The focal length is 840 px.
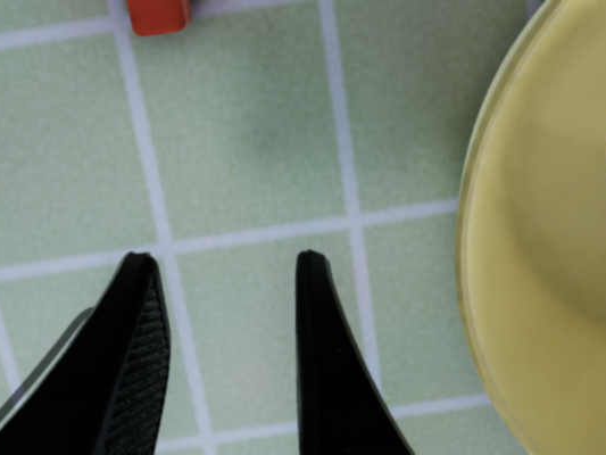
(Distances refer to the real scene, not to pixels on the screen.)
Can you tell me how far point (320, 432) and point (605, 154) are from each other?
0.321 ft

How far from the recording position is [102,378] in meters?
0.11

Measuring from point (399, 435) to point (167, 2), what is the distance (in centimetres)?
8.8

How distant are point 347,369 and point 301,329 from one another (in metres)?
0.01

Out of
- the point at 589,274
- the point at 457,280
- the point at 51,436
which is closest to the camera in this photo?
the point at 51,436

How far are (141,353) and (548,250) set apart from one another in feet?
0.30

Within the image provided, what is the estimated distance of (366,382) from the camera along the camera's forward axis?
0.11 meters

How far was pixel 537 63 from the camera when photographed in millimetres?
161

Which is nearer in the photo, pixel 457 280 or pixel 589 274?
pixel 457 280

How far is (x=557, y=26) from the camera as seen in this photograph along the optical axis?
0.16m

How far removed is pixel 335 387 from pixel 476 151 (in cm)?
4.0

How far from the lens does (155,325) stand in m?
0.13

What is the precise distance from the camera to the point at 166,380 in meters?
0.14

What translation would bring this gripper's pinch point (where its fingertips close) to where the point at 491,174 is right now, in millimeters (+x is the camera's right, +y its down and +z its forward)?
(49, -21, 21)

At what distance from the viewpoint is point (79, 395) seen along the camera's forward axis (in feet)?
0.35

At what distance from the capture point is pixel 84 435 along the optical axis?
102 millimetres

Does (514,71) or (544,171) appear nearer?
(514,71)

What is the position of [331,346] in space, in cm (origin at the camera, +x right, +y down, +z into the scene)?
(0.4, 1.6, 11.6)

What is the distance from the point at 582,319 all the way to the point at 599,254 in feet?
0.05

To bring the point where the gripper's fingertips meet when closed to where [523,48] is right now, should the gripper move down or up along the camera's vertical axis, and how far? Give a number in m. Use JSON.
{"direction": "up", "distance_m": 0.036}

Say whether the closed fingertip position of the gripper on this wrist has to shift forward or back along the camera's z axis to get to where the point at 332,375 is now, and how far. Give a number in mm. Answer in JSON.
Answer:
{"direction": "back", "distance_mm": 32}

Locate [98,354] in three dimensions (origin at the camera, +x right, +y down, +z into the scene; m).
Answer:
(-0.028, 0.017, 0.115)

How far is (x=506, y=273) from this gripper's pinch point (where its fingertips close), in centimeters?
5.8

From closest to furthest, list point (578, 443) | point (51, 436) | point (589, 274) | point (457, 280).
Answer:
1. point (51, 436)
2. point (457, 280)
3. point (578, 443)
4. point (589, 274)

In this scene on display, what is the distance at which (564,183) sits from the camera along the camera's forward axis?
171mm

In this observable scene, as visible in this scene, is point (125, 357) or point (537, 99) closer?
point (125, 357)

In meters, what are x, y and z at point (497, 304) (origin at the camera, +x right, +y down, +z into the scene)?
(0.037, 0.014, 0.158)
